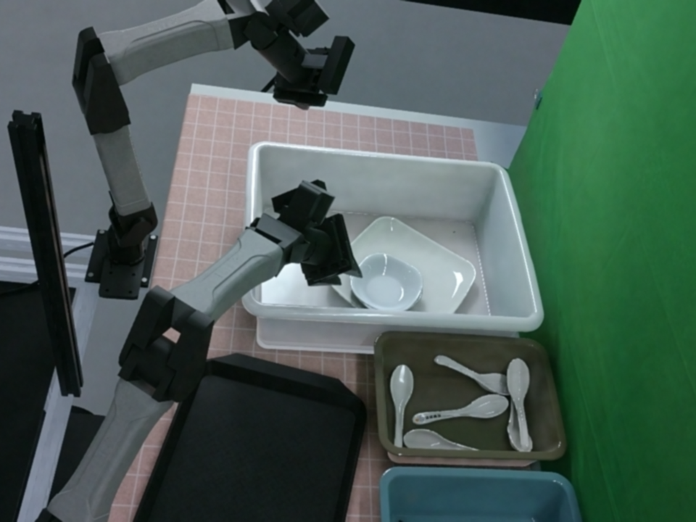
Prompt: Hey, which is nearer the camera, the point at (x=673, y=321) or the white spoon at (x=486, y=404)? Answer in JSON.
Response: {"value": "point at (x=673, y=321)"}

Prompt: So how far away from us is the point at (x=89, y=452) in this picture, in cm? Answer in JSON.
Response: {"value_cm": 105}

Prompt: The point at (x=275, y=23) is how far from the camera, in cm? Answer in JSON.
Response: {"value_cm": 126}

Prompt: Compute the depth of the point at (x=0, y=371) in camera coordinates. (in cm) Answer in JSON.
Response: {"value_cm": 138}

Prompt: Estimate the distance from the camera to the point at (x=25, y=320). (in cm) Answer in JSON.
Response: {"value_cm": 145}

Prompt: Judging from the image, how far is the point at (x=25, y=320) from the white spoon at (x=486, y=404), in cm? Answer in JSON.
Response: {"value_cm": 82}

Prompt: Find the distance between the point at (x=563, y=106) and the camera. (in cm) Answer in JSON.
Response: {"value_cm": 148}

Prompt: How much distance separates the camera from the point at (x=335, y=448), in cm? Answer in JSON.
Response: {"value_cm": 133}

